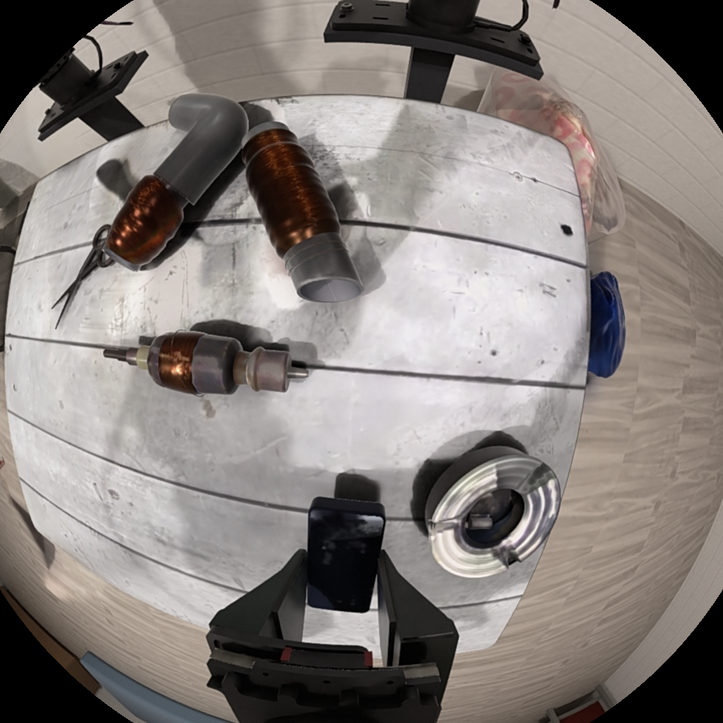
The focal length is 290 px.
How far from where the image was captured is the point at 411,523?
0.553ft

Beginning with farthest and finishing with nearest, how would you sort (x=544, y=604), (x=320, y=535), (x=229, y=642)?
(x=544, y=604)
(x=320, y=535)
(x=229, y=642)

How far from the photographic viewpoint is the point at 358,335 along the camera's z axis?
164mm

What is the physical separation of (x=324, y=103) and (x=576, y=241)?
21.0 centimetres

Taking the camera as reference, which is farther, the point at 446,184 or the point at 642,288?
the point at 642,288

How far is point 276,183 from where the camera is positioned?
0.406 feet

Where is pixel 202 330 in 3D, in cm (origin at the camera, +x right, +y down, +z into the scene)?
(-9.9, -2.0, 16.4)

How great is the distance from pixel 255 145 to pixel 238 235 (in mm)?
58

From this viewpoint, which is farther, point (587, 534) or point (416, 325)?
point (587, 534)

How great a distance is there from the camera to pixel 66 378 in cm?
16.7

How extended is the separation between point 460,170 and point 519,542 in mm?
244

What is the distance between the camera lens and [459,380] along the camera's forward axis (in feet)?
0.541

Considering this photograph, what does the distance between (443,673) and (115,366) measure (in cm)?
26.7

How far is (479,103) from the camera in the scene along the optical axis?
0.388 m

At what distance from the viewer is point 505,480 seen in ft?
0.468

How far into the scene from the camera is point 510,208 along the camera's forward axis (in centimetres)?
16.0

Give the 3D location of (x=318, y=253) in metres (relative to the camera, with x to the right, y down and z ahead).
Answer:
(-0.020, -0.050, 0.128)
